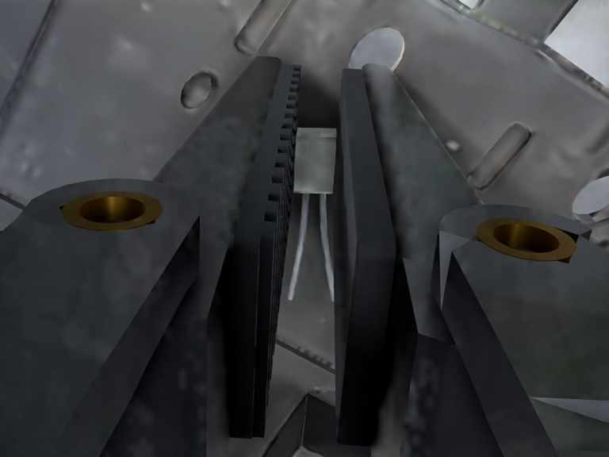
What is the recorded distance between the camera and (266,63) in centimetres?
10.5

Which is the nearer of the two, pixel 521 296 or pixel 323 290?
pixel 521 296

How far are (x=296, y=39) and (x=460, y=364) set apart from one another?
0.274 ft

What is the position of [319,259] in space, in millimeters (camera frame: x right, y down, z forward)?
(3, 6, 128)

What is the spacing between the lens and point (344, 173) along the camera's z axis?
8.1 cm

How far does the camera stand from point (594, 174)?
12.0cm

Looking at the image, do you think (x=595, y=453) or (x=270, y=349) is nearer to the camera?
(x=595, y=453)

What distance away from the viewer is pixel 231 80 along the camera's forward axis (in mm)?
117

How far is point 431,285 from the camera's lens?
45 mm

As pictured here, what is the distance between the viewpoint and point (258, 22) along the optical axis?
4.54 inches

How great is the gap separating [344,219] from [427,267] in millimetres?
26

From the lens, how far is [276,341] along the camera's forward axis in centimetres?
13.3

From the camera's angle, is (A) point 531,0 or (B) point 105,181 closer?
(B) point 105,181

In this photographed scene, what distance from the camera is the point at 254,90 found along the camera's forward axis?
0.296 ft

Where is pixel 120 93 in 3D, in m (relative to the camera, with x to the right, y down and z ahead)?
(-0.031, -0.023, 0.118)

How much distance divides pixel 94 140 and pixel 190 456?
8.7cm

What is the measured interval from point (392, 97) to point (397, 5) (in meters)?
0.028

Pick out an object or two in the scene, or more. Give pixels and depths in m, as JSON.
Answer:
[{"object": "small white component", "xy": [312, 164], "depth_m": 0.113}]
